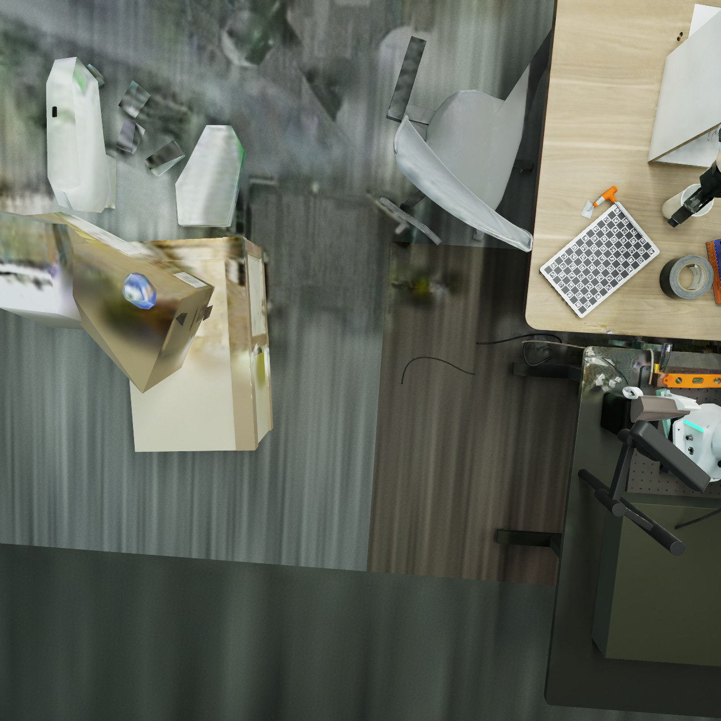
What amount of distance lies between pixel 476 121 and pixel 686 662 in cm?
180.6

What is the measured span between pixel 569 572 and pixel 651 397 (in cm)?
61.2

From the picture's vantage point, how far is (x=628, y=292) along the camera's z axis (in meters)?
1.404

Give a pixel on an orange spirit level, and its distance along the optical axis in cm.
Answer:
(676,378), 129.6 cm

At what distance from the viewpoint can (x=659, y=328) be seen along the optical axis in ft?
4.636

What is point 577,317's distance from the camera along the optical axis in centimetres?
141.7

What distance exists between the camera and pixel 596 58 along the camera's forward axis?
4.386 ft

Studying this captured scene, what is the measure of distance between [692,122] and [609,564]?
1229mm

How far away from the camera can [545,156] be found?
4.492 feet

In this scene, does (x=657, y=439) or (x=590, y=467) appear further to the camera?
(x=590, y=467)

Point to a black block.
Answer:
(617, 409)

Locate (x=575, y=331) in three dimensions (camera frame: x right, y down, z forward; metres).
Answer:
(0.664, -0.090, 1.421)

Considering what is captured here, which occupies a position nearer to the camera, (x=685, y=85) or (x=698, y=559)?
(x=685, y=85)

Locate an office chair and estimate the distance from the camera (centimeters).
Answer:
(485, 139), 158.5 centimeters

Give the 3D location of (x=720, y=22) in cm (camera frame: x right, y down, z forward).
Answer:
(87.5, -82.1, 111.8)

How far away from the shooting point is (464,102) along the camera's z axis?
158.2 cm

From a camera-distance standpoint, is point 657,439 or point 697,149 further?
point 697,149

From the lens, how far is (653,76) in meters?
1.338

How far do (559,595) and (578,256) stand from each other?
3.424ft

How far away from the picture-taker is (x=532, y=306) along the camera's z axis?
1.417 metres
